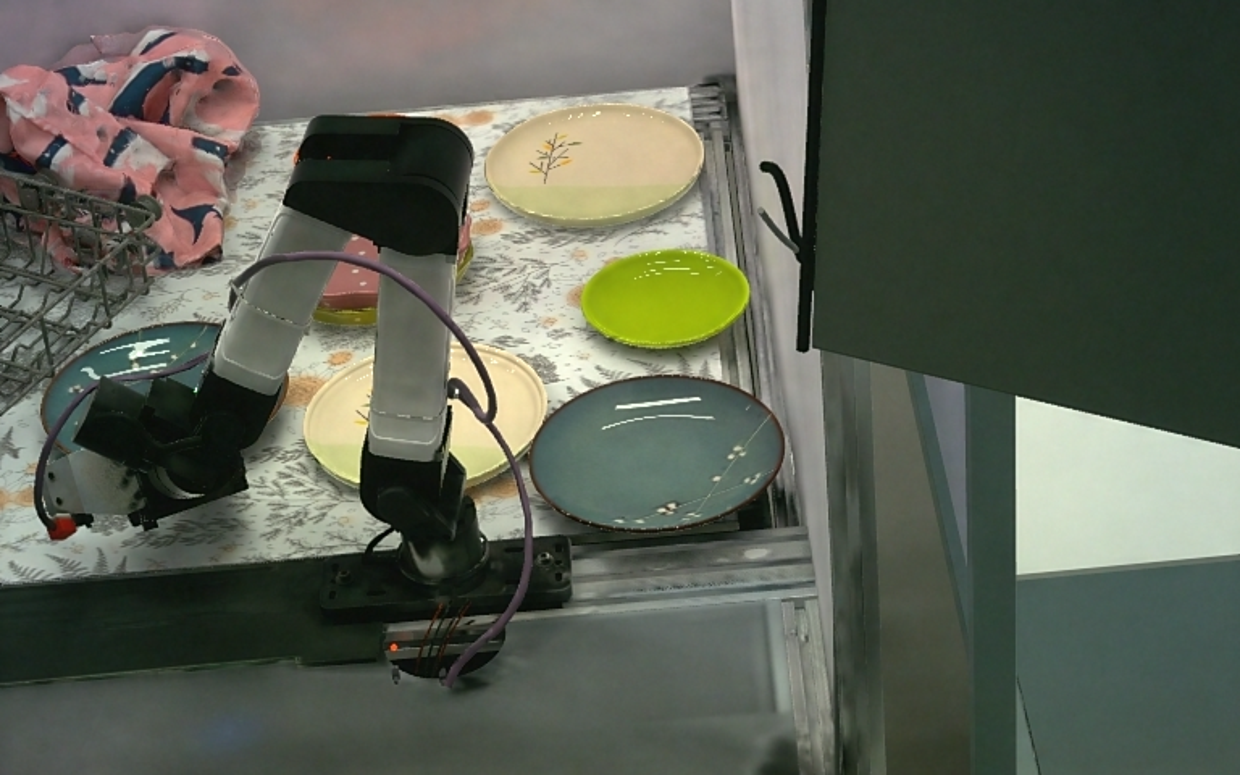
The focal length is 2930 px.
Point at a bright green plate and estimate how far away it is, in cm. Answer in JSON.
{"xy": [627, 291], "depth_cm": 266.5}
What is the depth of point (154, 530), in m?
2.444
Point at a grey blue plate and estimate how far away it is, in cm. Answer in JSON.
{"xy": [612, 443], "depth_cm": 247.5}
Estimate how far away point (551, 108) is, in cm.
295.1
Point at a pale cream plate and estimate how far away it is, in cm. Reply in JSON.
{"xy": [625, 160], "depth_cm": 284.4}
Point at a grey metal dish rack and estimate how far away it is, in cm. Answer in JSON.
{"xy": [138, 215], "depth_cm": 268.4}
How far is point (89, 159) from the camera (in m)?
2.750
